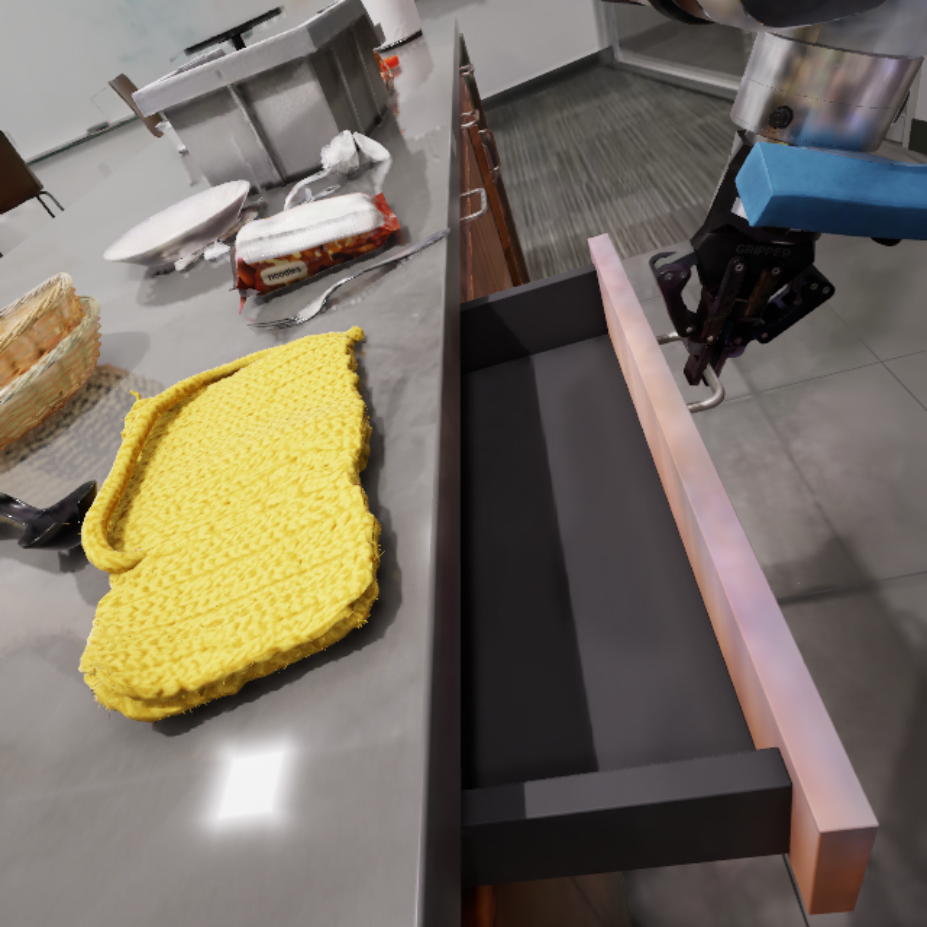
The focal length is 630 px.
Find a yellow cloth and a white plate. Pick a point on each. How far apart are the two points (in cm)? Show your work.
Yellow cloth: pixel (206, 559), depth ≈ 31.9 cm
White plate: pixel (177, 220), depth ≈ 91.4 cm
Difference across the image ≈ 49.3 cm
Depth difference = 91.4 - 31.9 = 59.5 cm
Total distance = sqrt(difference across the image^2 + depth difference^2) = sqrt(49.3^2 + 59.5^2) = 77.3 cm
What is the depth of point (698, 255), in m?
0.426
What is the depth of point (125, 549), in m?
0.344
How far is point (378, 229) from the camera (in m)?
0.593
